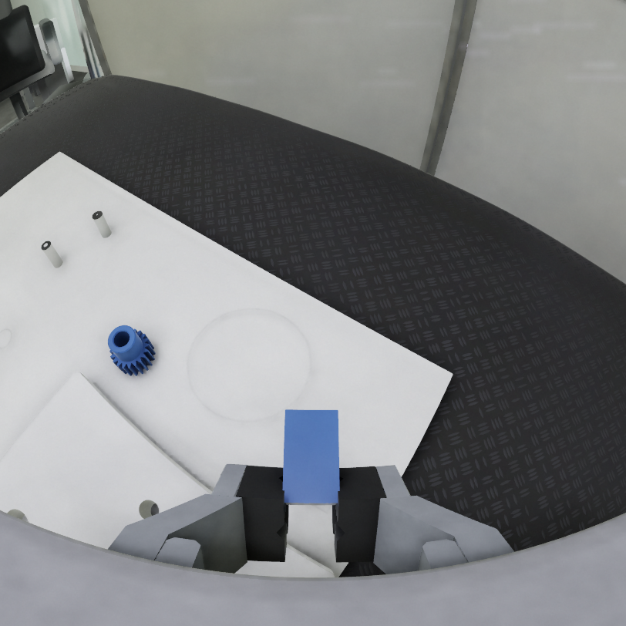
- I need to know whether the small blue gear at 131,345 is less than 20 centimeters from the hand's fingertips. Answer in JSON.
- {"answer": true}
